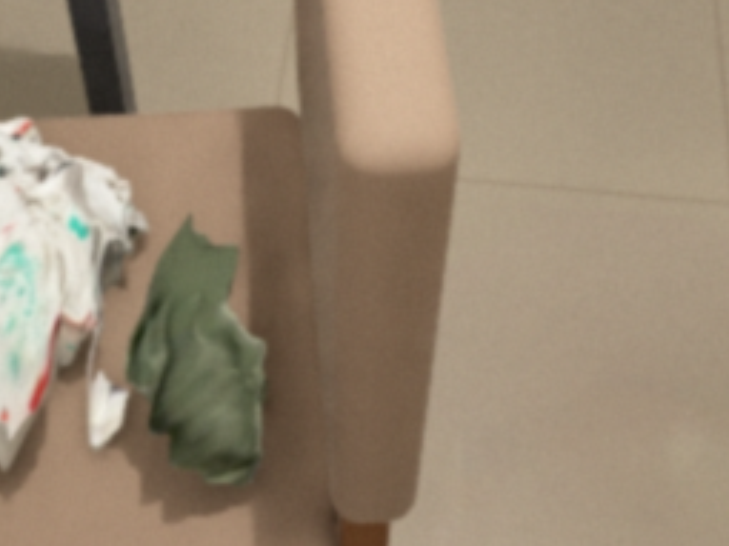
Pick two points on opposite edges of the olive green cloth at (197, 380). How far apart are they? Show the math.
Physical span ≈ 17.7 cm
Edges: (197, 232), (197, 471)
Span in the image = 471 - 232 = 239 px
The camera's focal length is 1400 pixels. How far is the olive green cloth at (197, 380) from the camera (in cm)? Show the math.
Distance = focal length × physical span / span in the image = 1400 × 17.7 / 239 = 103.7 cm
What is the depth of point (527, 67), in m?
1.921
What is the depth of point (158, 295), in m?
1.021
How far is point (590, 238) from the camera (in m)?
1.740
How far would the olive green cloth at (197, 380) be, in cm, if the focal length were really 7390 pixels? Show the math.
Distance = focal length × physical span / span in the image = 7390 × 17.7 / 239 = 547.3 cm
